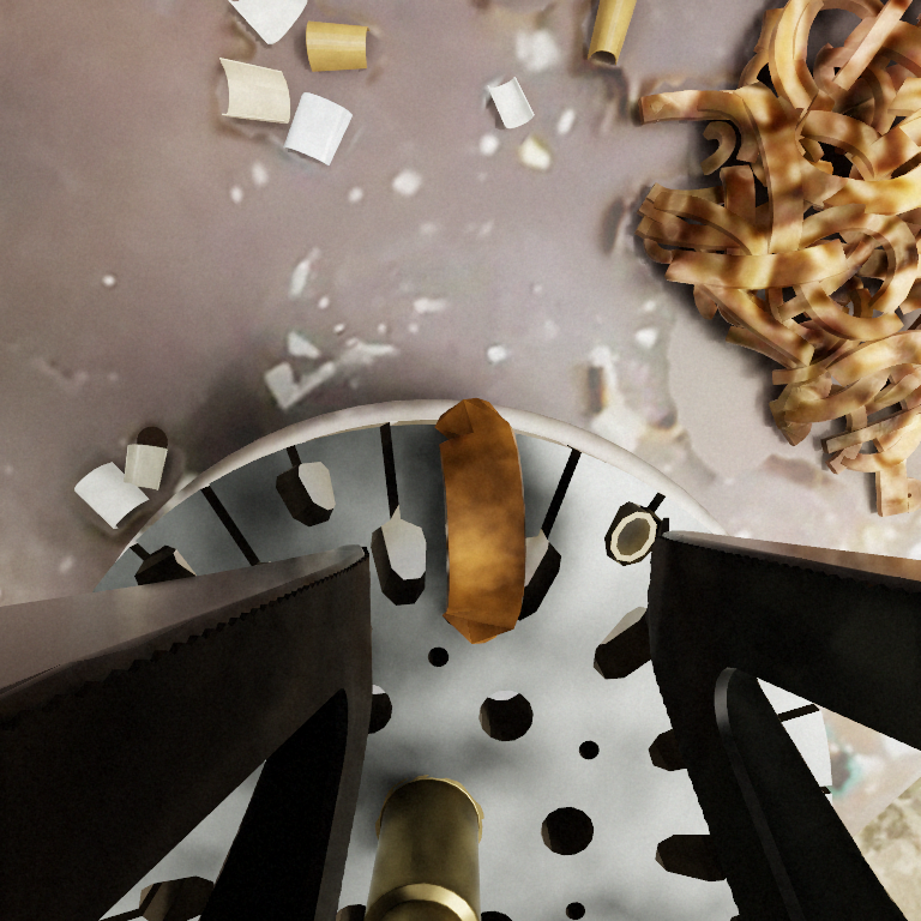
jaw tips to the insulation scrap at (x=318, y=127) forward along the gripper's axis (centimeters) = 12.8
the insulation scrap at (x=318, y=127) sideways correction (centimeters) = left by 4.7
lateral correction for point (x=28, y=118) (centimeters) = left by 13.3
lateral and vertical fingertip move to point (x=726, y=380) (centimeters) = right by 7.5; up by 0.5
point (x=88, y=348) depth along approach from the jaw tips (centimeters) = 11.9
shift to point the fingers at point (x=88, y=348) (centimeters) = left by 12.0; up by 1.5
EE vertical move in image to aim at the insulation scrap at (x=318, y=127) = up
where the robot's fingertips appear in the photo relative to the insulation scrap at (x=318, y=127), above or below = below
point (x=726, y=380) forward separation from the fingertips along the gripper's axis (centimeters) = 11.7
